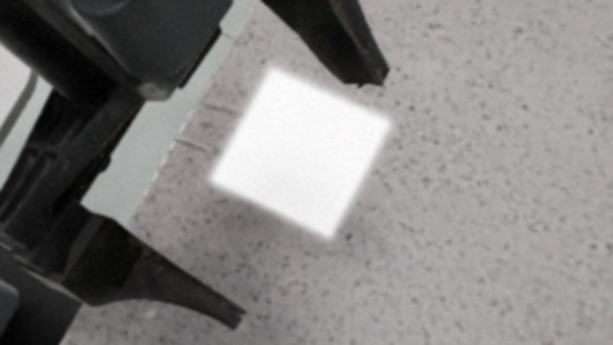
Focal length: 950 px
3D distance between point [102, 279] and point [81, 52]	0.068 metres.
3D distance between point [130, 193] and point [543, 225]	0.978 metres.
3D distance between point [94, 239] and point [610, 162]	0.281 metres.
point [251, 121] distance from viewpoint	0.480 metres.
more remote of point [81, 52] and point [610, 162]	Point [610, 162].
